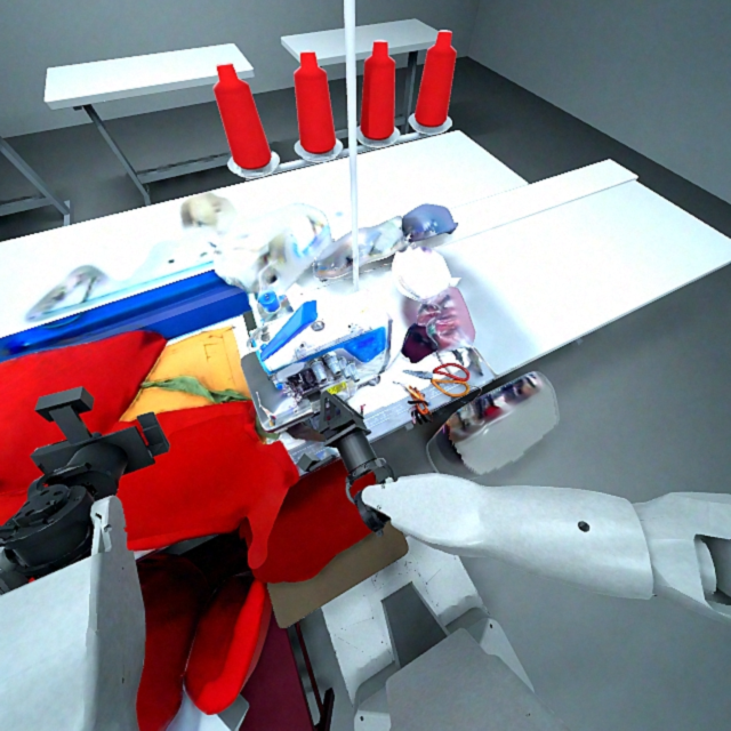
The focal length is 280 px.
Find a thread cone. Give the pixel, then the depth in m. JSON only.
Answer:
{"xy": [307, 102], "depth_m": 0.473}

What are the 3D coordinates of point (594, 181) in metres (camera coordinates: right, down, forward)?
(1.033, -0.832, 1.265)

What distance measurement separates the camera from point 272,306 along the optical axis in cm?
58.8

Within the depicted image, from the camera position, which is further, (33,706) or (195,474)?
(195,474)

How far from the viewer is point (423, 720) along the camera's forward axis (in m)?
0.356

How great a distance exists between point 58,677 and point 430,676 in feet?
1.518

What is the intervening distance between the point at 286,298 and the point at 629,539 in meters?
0.648

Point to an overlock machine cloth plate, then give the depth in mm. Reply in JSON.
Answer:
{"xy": [279, 401], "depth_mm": 649}

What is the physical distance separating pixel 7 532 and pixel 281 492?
0.417 meters

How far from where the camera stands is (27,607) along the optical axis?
0.224 m

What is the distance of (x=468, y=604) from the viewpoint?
3.106ft

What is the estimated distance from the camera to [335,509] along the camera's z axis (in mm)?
779

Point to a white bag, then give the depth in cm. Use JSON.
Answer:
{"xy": [419, 274], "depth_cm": 76.1}

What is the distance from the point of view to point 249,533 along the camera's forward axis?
0.763 m

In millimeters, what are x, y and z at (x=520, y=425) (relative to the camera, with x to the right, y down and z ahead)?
(568, 220, 1030)

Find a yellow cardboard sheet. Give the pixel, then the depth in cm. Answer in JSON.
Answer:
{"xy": [218, 362], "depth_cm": 80.0}

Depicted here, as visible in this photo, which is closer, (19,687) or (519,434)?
(19,687)

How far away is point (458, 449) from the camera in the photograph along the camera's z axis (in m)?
1.048

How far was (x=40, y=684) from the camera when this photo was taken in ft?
0.658

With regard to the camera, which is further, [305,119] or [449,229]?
[449,229]
